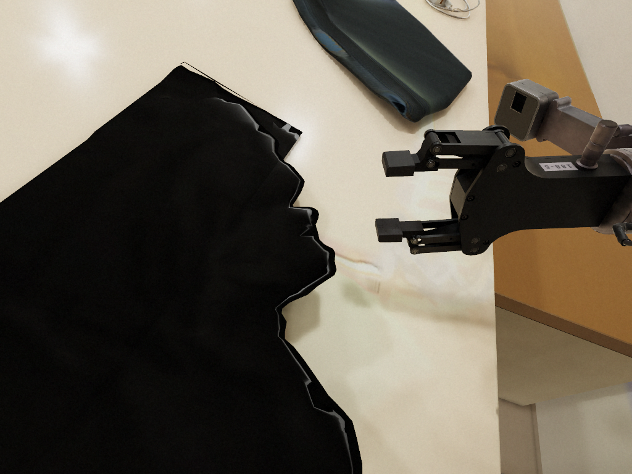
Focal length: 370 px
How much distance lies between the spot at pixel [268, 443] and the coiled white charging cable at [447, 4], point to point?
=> approximately 0.815 meters
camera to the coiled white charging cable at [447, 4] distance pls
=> approximately 0.717 meters
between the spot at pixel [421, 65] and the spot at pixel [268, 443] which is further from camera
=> the spot at pixel [421, 65]
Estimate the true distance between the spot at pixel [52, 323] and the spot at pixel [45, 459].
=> approximately 0.076 meters
